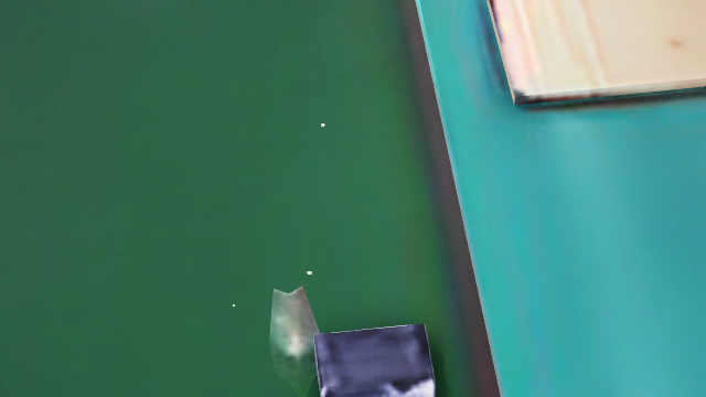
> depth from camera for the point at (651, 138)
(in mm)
About 1063 mm.
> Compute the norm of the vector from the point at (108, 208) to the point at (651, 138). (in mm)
About 245 mm.
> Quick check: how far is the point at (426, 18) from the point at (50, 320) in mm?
About 242 mm.
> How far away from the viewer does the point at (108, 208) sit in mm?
About 1048 mm.
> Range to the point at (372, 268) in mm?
About 1021 mm.
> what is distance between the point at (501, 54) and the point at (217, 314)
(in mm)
About 195 mm.
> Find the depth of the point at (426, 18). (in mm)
About 1119 mm.
